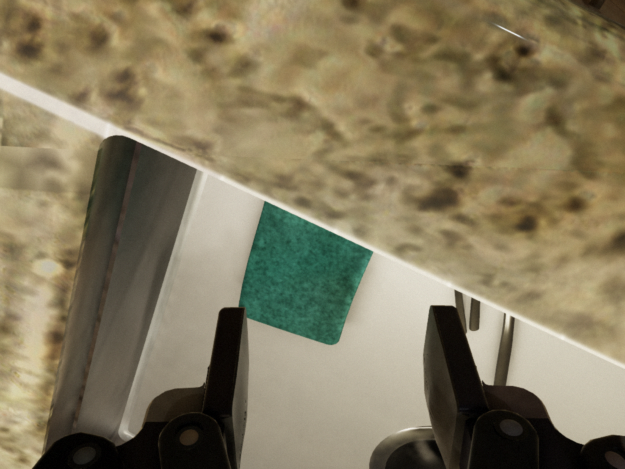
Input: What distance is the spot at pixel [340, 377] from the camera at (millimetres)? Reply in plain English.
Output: Along the camera's viewing axis, the spot at pixel [340, 377] is 434 mm out.
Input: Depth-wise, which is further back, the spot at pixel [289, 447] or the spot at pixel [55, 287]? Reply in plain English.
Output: Between the spot at pixel [289, 447] and the spot at pixel [55, 287], the greater distance from the camera belongs to the spot at pixel [289, 447].
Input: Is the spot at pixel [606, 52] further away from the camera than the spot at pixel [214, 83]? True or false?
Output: false
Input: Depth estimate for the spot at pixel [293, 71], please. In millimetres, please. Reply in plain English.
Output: Relative to the camera, the spot at pixel [293, 71] sits at a depth of 174 mm.
